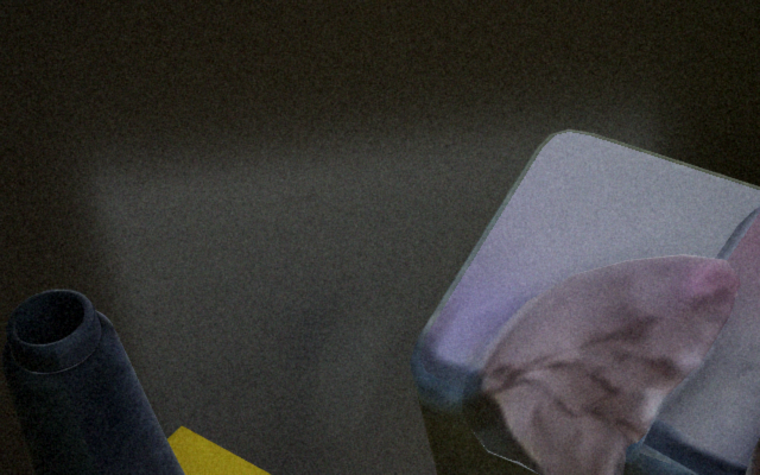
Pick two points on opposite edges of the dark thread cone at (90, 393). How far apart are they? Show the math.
Physical span ~ 5.1 cm
Endpoints: (19, 428), (135, 372)
Span in pixels = sqrt((135 - 19)**2 + (428 - 372)**2) = 129 px
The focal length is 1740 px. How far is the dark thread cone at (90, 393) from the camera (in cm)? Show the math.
Distance = focal length * physical span / span in pixels = 1740 * 5.1 / 129 = 68.8 cm
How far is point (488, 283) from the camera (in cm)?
91.8
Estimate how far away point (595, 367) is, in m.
0.812
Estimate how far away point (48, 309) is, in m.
0.695
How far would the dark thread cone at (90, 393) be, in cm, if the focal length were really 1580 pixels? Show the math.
Distance = focal length * physical span / span in pixels = 1580 * 5.1 / 129 = 62.5 cm
